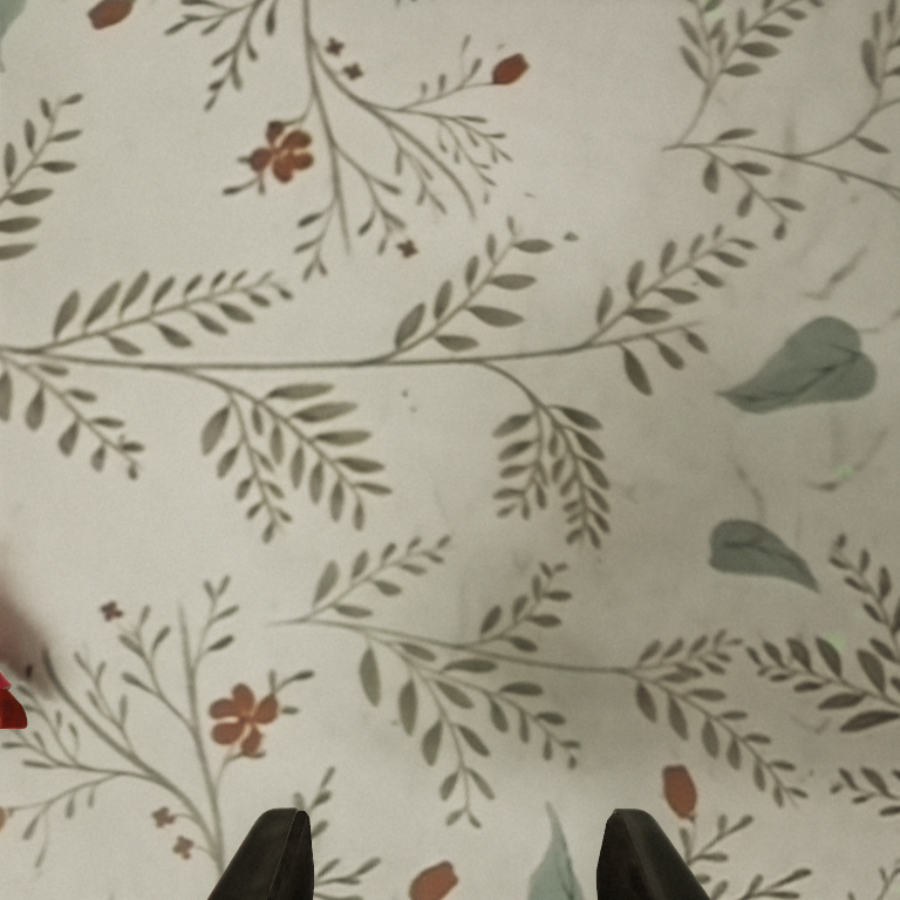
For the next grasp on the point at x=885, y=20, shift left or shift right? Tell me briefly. That's right.
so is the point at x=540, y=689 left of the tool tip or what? No
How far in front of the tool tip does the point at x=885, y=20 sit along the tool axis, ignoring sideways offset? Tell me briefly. The point at x=885, y=20 is 5 inches ahead.
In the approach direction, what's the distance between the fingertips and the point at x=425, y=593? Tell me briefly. The point at x=425, y=593 is 2 inches ahead.
